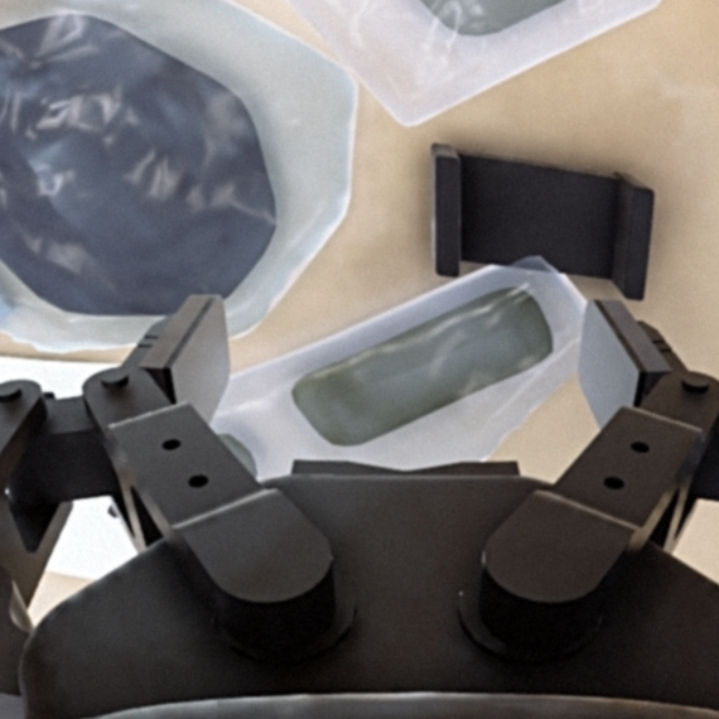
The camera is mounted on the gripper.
I want to know how far the black rectangular phone clamp at (593, 233) is from the camera. I need it in millimeters.

195 mm

Can you estimate how far the spot at (660, 344) is from the black rectangular phone clamp at (593, 233), in millimeters?

76 mm

Tell me how far into the scene the spot at (14, 598) sits, measured from the camera. I need it in millimeters.

76 mm

